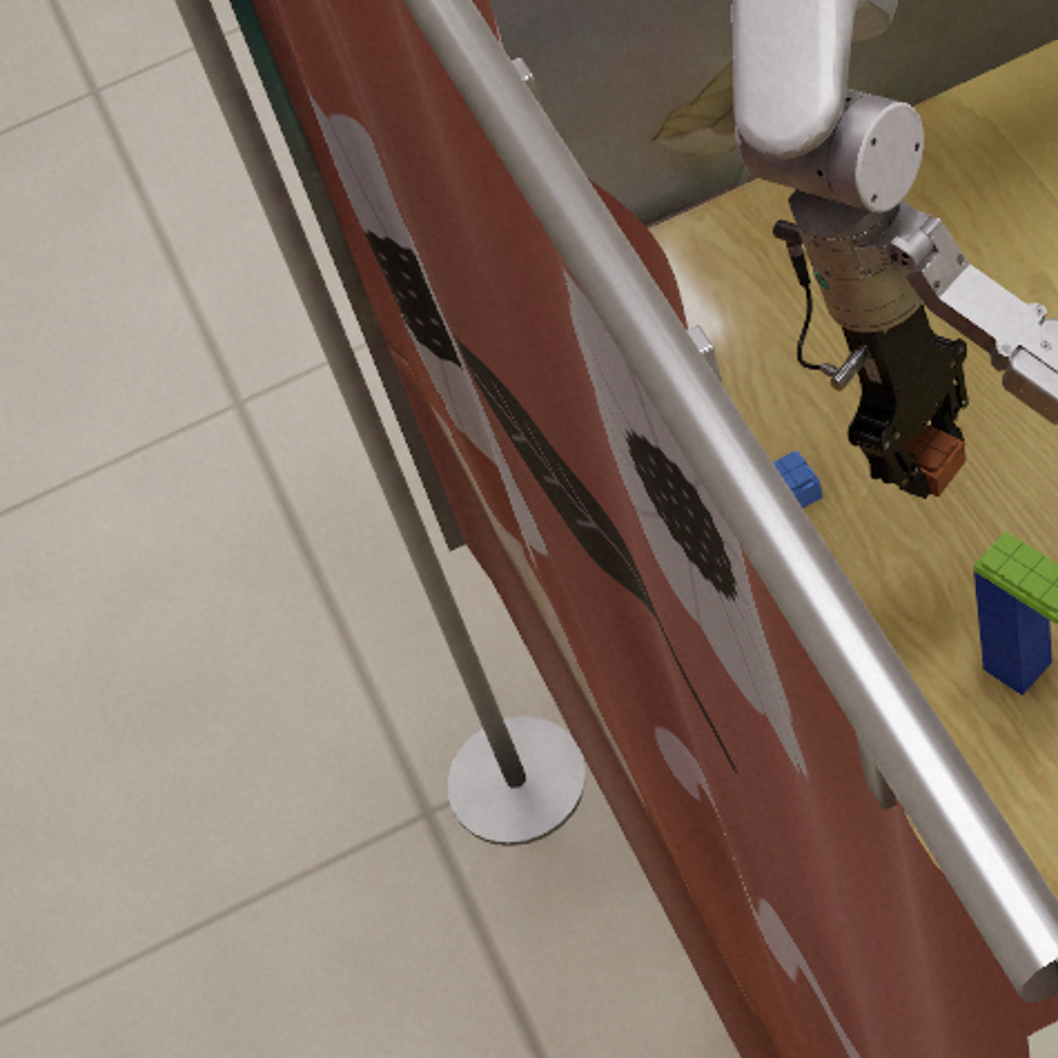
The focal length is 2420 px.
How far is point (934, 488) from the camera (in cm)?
144.1
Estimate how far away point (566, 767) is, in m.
2.40
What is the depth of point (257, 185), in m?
1.72
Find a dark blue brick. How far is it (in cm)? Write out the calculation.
Location: (1023, 673)
Edges: (982, 669), (1050, 660)
Size in the image = sqrt((1050 - 982)^2 + (669 - 660)^2) = 69 px
True size: about 4.4 cm
Depth = focal length * true size / size in the image = 2420 * 4.4 / 69 = 154.3 cm
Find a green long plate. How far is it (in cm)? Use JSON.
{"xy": [1034, 569], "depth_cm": 144.4}
